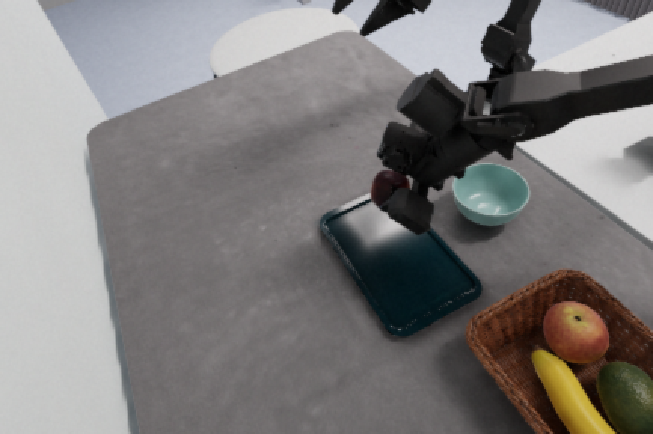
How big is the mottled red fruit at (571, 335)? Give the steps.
Real size ≈ 6.9 cm
Endpoints: (555, 352), (595, 312)
Size in pixels = √((595 − 555)² + (352 − 312)²) = 57 px
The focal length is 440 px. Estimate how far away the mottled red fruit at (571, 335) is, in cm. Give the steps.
Depth = focal length × real size / size in pixels = 440 × 6.9 / 57 = 53.3 cm
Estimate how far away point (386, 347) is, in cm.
63.5
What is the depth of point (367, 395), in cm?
59.4
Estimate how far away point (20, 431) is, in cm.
40.3
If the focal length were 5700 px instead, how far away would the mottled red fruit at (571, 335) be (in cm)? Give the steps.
Depth = focal length × real size / size in pixels = 5700 × 6.9 / 57 = 690.0 cm
